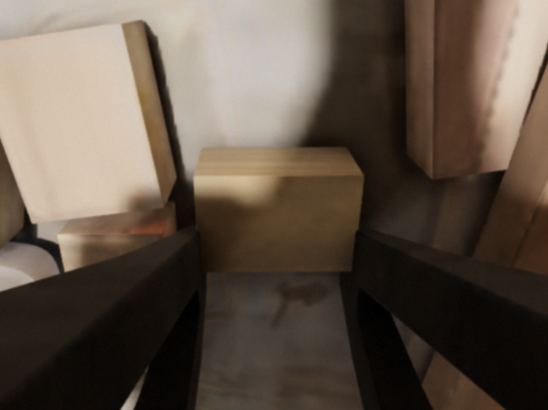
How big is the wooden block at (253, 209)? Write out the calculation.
True span ≈ 3.0 cm
Edge pixels: (195, 209), (360, 209)
Span in the image = 360 - 195 = 165 px
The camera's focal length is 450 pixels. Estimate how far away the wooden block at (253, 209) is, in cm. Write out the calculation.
Distance = focal length · true span / span in the image = 450 · 3.0 / 165 = 8.2 cm
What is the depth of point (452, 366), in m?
0.097
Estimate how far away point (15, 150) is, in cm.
7.8
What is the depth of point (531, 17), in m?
0.069
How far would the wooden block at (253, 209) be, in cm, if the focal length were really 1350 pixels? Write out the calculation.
Distance = focal length · true span / span in the image = 1350 · 3.0 / 165 = 24.5 cm
